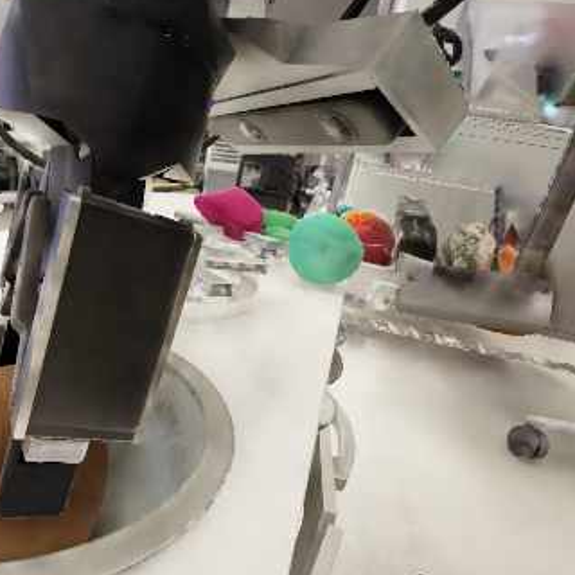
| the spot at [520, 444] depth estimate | 1.098 meters |
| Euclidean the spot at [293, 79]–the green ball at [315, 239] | 0.223 meters |
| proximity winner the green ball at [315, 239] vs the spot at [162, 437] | the spot at [162, 437] |
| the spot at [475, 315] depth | 1.452 meters |
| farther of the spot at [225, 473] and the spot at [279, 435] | the spot at [279, 435] |
